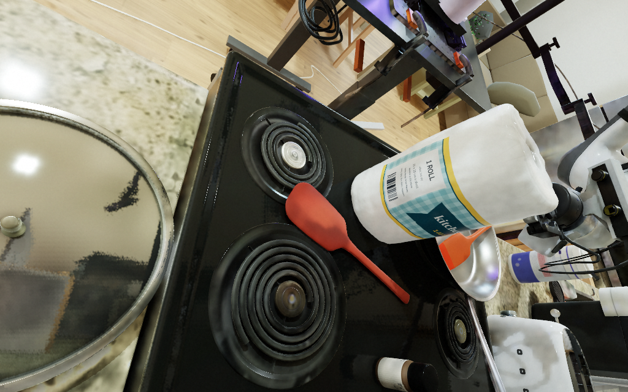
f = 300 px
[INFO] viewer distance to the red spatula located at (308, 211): 48.8 centimetres.
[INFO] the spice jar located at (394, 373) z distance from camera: 46.1 centimetres.
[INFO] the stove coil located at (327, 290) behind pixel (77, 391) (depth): 15.2 centimetres.
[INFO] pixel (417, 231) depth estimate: 51.1 centimetres.
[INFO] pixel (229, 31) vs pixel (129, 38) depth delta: 39.2 centimetres.
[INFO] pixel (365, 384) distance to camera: 46.9 centimetres.
